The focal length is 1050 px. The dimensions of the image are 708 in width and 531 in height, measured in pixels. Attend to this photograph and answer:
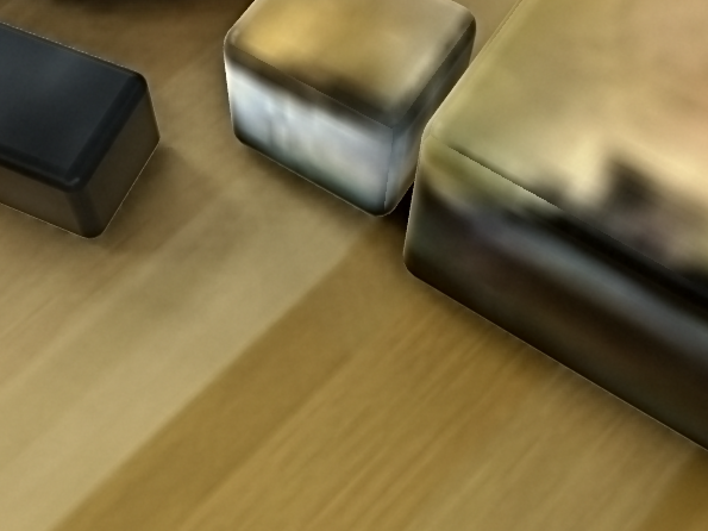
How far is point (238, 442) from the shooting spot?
0.169 m

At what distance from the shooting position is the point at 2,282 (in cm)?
18.1

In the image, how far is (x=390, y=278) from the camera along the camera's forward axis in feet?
0.601

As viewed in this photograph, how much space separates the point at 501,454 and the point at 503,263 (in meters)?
0.033

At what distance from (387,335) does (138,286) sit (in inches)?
1.73

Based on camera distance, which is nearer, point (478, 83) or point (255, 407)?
point (478, 83)

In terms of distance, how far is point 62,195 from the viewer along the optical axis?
0.169 meters

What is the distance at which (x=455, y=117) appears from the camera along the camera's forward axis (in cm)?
14.4

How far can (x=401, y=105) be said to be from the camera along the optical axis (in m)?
0.162

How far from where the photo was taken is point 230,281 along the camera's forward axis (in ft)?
0.597

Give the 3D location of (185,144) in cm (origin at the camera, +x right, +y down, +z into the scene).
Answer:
(-3.2, -2.3, 19.5)

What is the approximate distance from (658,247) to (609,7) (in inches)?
1.53

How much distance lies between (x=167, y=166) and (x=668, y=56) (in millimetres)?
90

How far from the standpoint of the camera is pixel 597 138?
14.3 cm

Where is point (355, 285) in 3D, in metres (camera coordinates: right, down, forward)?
(0.000, 0.003, 0.182)

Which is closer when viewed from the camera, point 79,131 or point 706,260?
point 706,260

